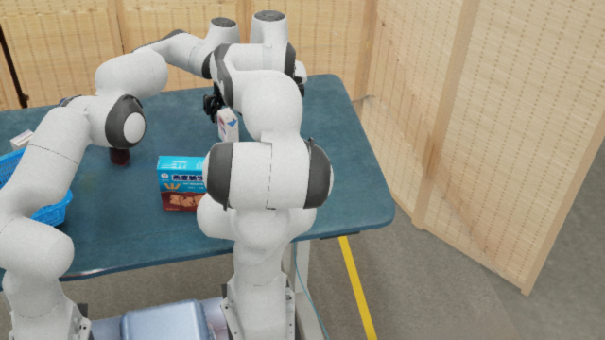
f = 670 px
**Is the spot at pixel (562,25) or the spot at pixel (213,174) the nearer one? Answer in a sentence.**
In the comparison between the spot at pixel (562,25) and the spot at pixel (213,174), the closer to the camera is the spot at pixel (213,174).

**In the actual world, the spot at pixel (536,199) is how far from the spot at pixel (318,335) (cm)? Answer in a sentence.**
The estimated distance from the spot at pixel (318,335) to the spot at pixel (536,199) is 94 cm.

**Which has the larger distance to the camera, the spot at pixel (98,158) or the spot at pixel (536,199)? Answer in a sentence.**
Comparing the spot at pixel (98,158) with the spot at pixel (536,199), the object at greater depth is the spot at pixel (536,199).

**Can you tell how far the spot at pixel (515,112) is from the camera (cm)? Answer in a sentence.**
From where the picture was taken, the spot at pixel (515,112) is about 225 cm away.

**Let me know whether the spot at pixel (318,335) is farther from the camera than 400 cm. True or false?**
false

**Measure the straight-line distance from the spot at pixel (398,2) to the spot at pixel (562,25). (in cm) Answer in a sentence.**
The distance from the spot at pixel (398,2) to the spot at pixel (562,25) is 68 cm.

